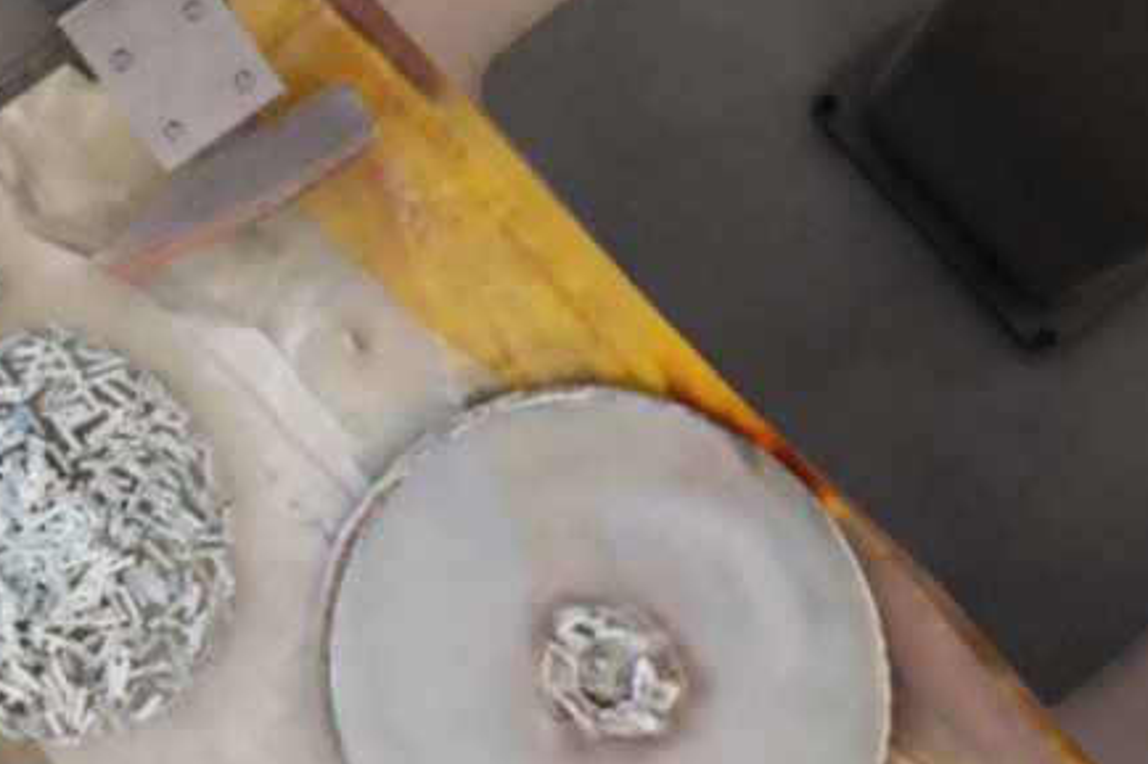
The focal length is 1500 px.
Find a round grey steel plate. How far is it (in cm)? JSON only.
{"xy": [641, 567], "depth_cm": 34.5}
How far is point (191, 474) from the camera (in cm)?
37.1
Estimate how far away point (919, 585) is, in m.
0.349
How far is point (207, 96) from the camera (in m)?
0.278
